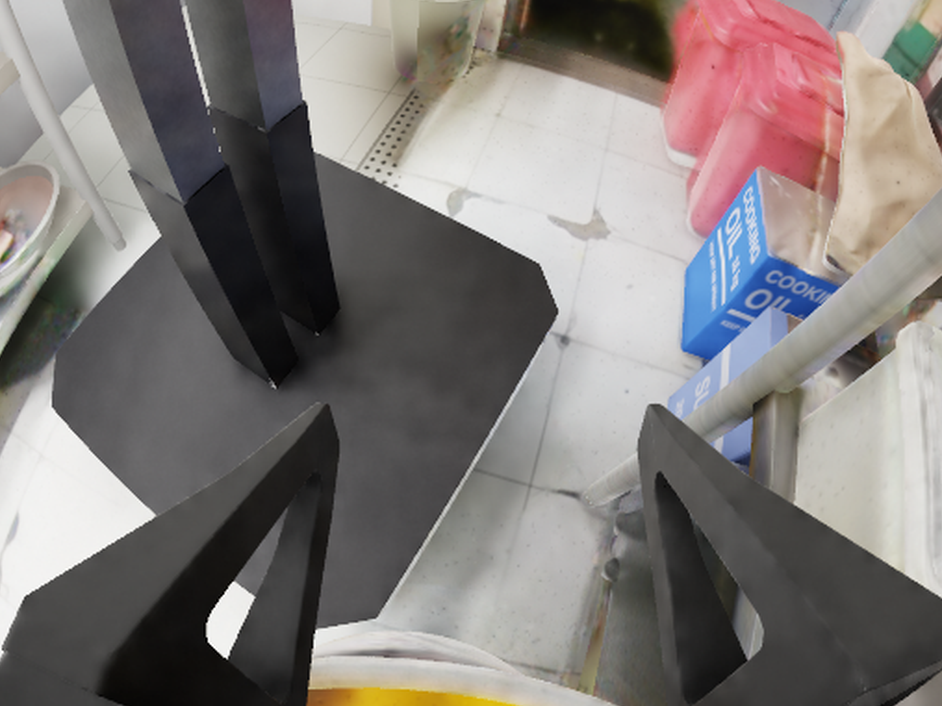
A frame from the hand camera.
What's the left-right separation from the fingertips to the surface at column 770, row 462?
8.7 in to the right

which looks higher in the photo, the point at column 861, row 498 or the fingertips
The fingertips

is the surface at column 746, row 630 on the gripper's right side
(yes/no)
Yes

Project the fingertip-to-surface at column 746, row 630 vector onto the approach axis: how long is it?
Approx. 1.7 in

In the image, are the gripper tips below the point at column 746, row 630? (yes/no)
No

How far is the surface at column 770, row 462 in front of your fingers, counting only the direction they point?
Approx. 6.2 in

